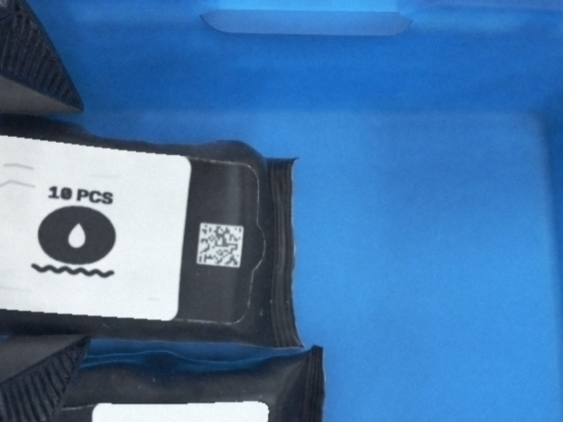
> Is pixel (269, 219) less than 100 mm from the camera?
nope
> At what distance from the camera does the black package located at (62, 210) appear? Reply in plain English.
Looks like 167 mm.
> At what distance from the camera does pixel (23, 198) appear? Reply in plain English.
Pixel (23, 198) sits about 165 mm away.
> How far is pixel (506, 213) to pixel (285, 235)? Reply in plain English.
approx 139 mm
> what's the real distance pixel (27, 361) to pixel (23, 198)
Reply in plain English.
Best guess: 50 mm.
> What's the length of the vector from pixel (269, 219) to the black package located at (62, 210)? Reply in plain English.
Looks like 66 mm.
> In three-dimensional space, how far apart are pixel (337, 158) and pixel (467, 3)? Reply in plain English.
Somewhere around 92 mm.
> closer one? pixel (337, 158) / pixel (27, 361)
Reply in plain English.
Pixel (27, 361), it seems.
